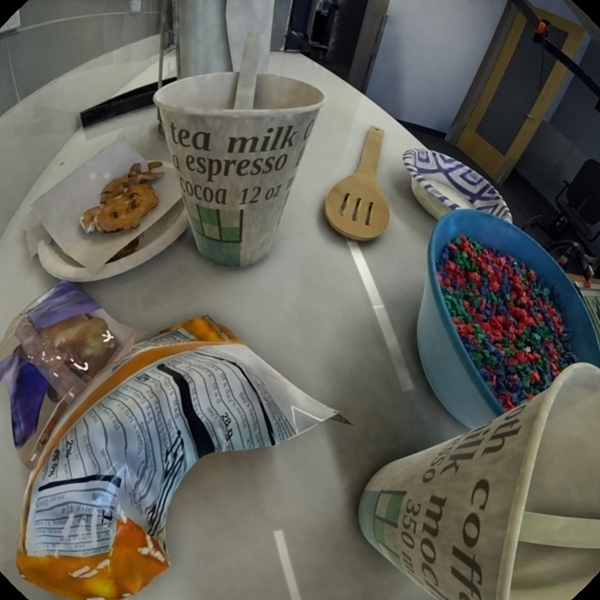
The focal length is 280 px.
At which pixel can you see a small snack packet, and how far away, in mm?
(43, 370), 81 mm

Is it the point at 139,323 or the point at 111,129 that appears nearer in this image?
the point at 139,323

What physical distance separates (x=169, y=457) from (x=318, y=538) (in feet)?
0.313

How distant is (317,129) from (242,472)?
40.7 cm

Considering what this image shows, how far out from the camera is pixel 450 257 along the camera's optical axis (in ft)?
0.591

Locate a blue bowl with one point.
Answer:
[477,411]

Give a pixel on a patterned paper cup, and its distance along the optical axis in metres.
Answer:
(234, 182), 0.123 metres

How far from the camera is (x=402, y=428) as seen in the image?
14.6 cm

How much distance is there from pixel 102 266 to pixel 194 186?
9.0 centimetres

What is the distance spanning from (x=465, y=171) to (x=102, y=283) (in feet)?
1.382

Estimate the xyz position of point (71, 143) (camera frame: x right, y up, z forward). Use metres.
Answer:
(-0.343, 0.235, 0.270)

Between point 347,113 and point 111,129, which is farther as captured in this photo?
point 347,113

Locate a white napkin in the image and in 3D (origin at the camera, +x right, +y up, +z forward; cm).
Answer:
(53, 206), at (-20.3, 7.7, 15.6)

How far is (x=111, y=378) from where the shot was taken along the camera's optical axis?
83 millimetres

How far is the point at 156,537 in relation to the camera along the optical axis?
0.070 m

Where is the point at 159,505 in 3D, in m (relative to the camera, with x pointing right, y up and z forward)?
(-0.048, -0.070, 0.069)

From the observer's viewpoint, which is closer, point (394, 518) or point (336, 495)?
point (394, 518)

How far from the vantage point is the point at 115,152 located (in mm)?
200

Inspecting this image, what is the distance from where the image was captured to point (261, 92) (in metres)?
0.144

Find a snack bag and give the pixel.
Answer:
(142,408)

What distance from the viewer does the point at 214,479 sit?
0.116 metres

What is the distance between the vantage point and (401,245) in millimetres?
233
